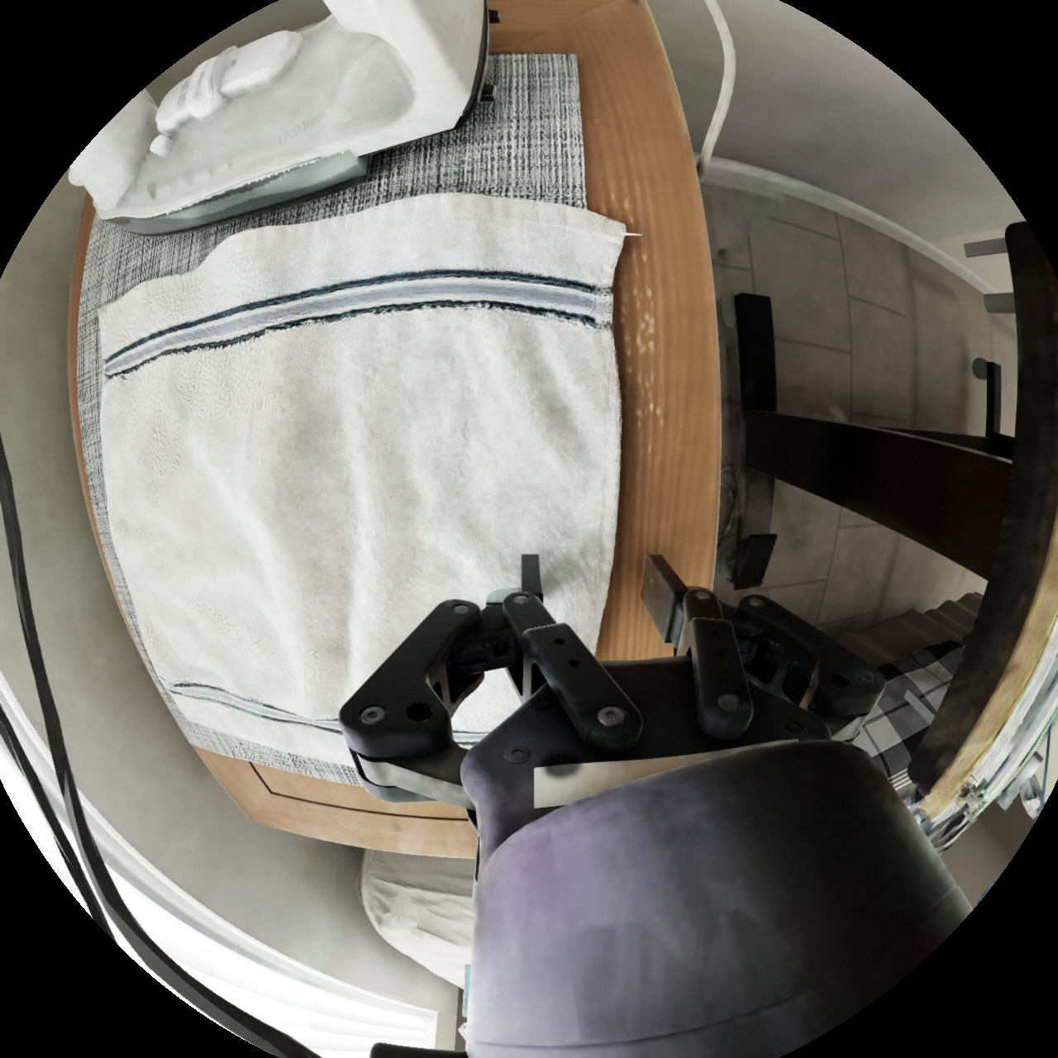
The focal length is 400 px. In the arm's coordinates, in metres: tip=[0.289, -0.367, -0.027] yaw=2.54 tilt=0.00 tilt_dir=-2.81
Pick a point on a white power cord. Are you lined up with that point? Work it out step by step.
White power cord: at (701, 169)
Where the gripper would land: (587, 564)
Error right in the picture ≈ 0.056 m
Error up in the picture ≈ 0.202 m
Picture right, in the arm's axes = (cos(yaw), sin(yaw)) = (cos(2.54), sin(2.54)) = (-0.824, 0.566)
Picture up, in the arm's axes = (-sin(yaw), cos(yaw)) = (-0.566, -0.824)
Move = error right × picture right + error up × picture up = 0.056 × (-0.824, 0.566) + 0.202 × (-0.566, -0.824) = (-0.160, -0.135) m
New position = tip + move = (0.289, -0.367) + (-0.160, -0.135) = (0.129, -0.502) m
Length of the move = √((-0.160)² + (-0.135)²) = 0.209 m
Lined up (within 0.02 m)? 0.209 ≥ 0.02, so no
